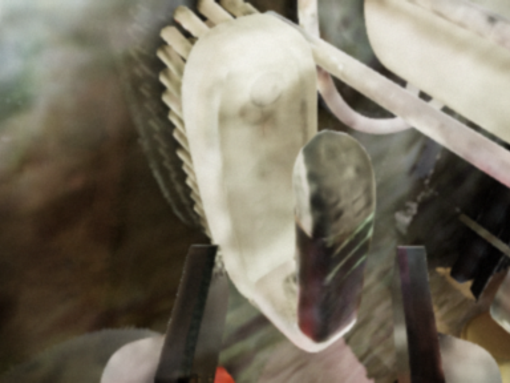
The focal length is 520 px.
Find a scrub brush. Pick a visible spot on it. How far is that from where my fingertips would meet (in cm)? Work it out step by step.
Where the fingertips would meet: pixel (308, 261), depth: about 14.0 cm
Scrub brush: pixel (279, 226), depth: about 17.3 cm
Ahead = object depth - fingertip depth = 17.3 - 14.0 = 3.3 cm
Right of the fingertips: about -1.1 cm
Down from the fingertips: about -0.7 cm
Total distance = sqrt(ahead^2 + right^2 + down^2) = sqrt(3.3^2 + (-1.1)^2 + (-0.7)^2) = 3.5 cm
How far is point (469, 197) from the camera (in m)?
0.324
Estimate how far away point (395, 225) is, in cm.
28.2
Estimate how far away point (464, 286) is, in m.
0.414
